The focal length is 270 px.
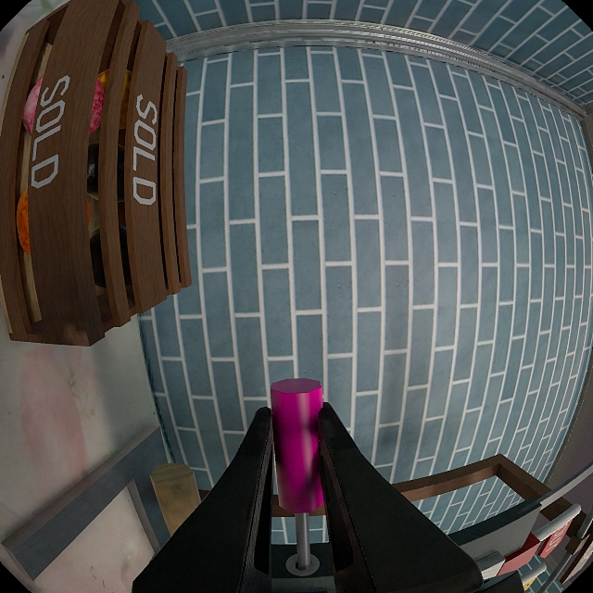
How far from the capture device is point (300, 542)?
8.9cm

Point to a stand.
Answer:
(161,484)

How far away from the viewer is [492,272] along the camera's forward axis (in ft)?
1.151

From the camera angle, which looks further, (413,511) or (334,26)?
(334,26)

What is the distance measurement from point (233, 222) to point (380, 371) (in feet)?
0.944

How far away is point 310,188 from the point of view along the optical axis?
338mm

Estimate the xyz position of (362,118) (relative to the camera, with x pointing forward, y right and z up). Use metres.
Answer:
(0.322, 0.093, 0.251)

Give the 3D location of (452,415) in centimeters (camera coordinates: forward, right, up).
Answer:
(38.2, 26.4, -20.2)

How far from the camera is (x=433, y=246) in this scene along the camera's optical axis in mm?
347

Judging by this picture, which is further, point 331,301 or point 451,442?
point 451,442

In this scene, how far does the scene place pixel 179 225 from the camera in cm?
26.2

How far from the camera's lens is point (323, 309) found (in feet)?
1.177

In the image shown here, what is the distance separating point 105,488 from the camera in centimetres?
17.7

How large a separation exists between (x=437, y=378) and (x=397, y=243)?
8.51 inches

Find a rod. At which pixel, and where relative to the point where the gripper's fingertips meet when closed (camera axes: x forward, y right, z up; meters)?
(300,474), offset (-0.012, 0.002, -0.020)

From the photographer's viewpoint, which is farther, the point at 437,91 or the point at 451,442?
the point at 451,442

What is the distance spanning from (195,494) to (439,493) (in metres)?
0.364

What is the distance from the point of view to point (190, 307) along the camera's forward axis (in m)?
0.359

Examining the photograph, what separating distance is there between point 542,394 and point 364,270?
0.485 meters
